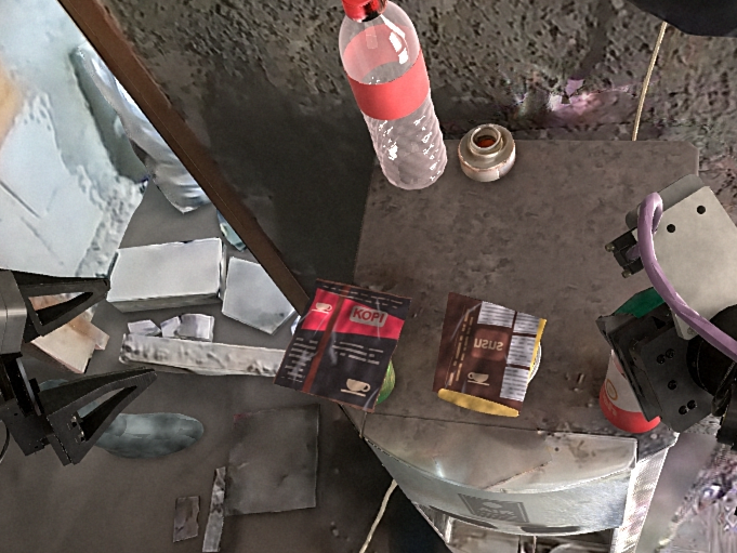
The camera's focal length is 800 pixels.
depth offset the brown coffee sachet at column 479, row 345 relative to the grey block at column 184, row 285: -1.58 m.
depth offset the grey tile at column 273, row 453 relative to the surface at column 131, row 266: -0.36 m.
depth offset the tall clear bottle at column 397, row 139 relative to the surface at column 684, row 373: 0.26 m.
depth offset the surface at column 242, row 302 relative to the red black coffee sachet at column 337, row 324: 1.51 m.
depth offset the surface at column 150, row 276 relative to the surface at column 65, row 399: 1.69 m.
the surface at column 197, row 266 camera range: 2.20 m.
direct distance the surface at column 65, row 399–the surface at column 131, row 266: 1.78 m.
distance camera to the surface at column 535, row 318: 0.60 m.
